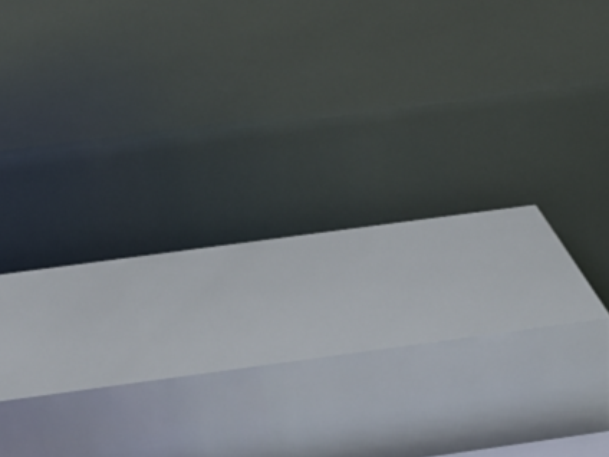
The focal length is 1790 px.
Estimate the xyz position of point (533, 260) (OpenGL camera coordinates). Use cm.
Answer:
(6.8, -1.0, -53.0)

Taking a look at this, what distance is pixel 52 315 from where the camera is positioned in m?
0.521

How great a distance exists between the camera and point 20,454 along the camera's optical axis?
48.5 centimetres

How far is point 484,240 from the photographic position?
54.5 cm

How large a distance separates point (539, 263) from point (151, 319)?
0.115 m

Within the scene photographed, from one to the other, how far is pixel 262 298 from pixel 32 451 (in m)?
0.082

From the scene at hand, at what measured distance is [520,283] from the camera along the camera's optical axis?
0.517 metres

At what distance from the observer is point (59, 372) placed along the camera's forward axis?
0.489m

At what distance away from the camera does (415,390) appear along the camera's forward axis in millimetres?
494

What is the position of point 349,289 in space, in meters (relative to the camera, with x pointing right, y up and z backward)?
(0.013, -0.018, -0.522)

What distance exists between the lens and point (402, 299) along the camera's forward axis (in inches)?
20.21

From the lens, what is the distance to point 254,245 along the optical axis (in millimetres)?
555

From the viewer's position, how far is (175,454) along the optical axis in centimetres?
49.2

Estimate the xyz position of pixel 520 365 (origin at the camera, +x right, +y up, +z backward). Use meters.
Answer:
(0.060, -0.038, -0.496)
